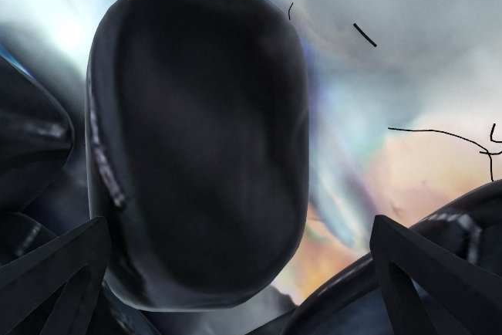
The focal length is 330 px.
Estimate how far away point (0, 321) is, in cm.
6.3
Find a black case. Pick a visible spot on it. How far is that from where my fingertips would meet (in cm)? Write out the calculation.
Where the fingertips would meet: at (242, 231), depth ≈ 11.2 cm
Black case: at (192, 241), depth ≈ 11.4 cm
Forward = object depth - fingertip depth = 11.4 - 11.2 = 0.2 cm
Right of the fingertips ≈ -1.8 cm
Down from the fingertips ≈ 0.5 cm
Total distance = sqrt(forward^2 + right^2 + down^2) = sqrt(0.2^2 + (-1.8)^2 + 0.5^2) = 1.9 cm
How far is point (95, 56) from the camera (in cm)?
10.0
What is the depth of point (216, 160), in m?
0.106
